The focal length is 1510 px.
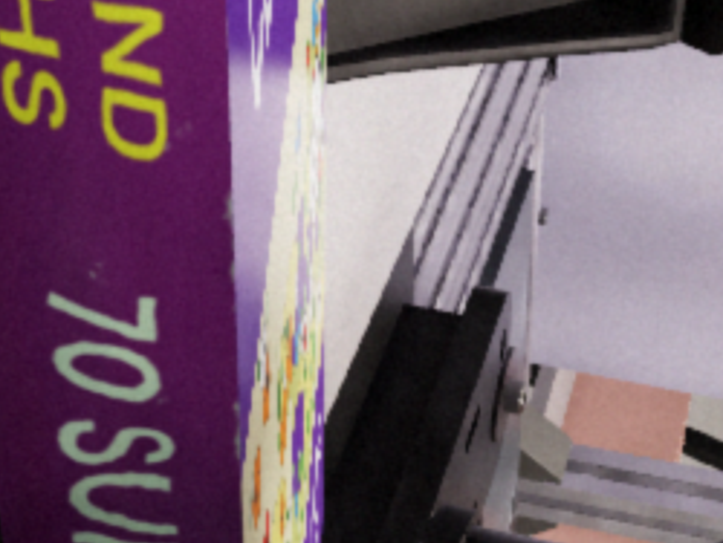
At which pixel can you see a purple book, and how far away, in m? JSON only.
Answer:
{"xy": [160, 478], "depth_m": 0.116}

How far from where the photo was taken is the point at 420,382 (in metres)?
0.399

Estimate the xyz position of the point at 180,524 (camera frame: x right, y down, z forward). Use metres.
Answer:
(-0.014, 0.020, 0.118)

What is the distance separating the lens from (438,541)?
35.1 centimetres

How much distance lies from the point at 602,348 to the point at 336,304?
431 mm

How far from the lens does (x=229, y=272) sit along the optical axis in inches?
4.21

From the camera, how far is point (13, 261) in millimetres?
107

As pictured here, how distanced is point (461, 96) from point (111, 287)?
1.114 ft

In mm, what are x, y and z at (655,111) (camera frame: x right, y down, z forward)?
(122, -66, 624)

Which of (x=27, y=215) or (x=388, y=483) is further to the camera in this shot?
(x=388, y=483)

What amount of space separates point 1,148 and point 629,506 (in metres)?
0.649

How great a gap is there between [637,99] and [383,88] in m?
0.293

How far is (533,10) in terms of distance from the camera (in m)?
0.268

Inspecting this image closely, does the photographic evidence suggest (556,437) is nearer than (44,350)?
No

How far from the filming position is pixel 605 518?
734 millimetres

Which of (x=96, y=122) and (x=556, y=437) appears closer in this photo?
(x=96, y=122)

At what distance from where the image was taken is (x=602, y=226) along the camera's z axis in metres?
0.685

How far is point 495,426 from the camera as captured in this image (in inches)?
16.60
